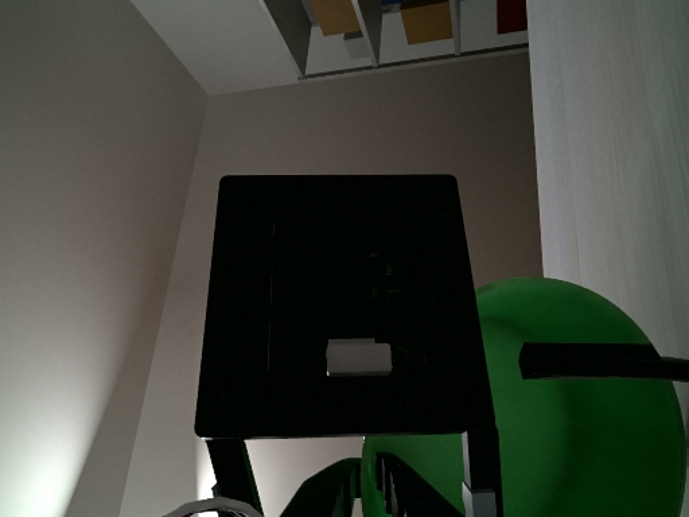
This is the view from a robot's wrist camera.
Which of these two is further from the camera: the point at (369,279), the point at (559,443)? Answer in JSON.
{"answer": "point at (559,443)"}
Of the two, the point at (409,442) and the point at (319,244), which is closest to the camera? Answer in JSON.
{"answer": "point at (319,244)"}
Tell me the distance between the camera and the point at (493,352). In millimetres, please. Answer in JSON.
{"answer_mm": 189}
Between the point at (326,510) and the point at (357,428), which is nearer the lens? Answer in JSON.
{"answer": "point at (357,428)"}
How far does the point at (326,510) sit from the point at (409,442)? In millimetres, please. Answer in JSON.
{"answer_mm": 62}
